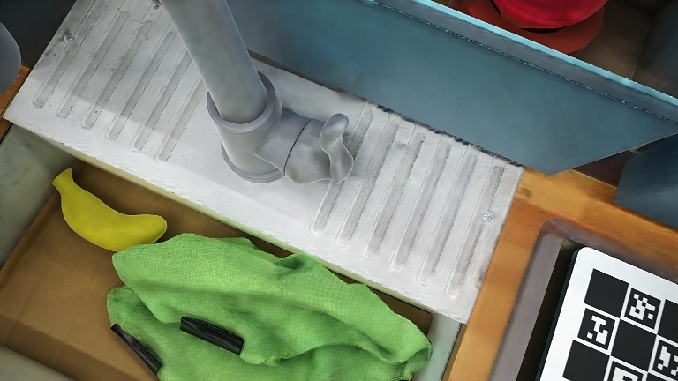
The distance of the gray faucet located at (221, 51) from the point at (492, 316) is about 218 millimeters.
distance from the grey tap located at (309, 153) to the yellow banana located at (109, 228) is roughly 200 millimeters
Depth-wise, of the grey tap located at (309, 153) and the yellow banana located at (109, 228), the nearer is the grey tap.
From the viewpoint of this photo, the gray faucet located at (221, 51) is 178 millimeters away.
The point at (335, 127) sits 205 millimeters from the camera.
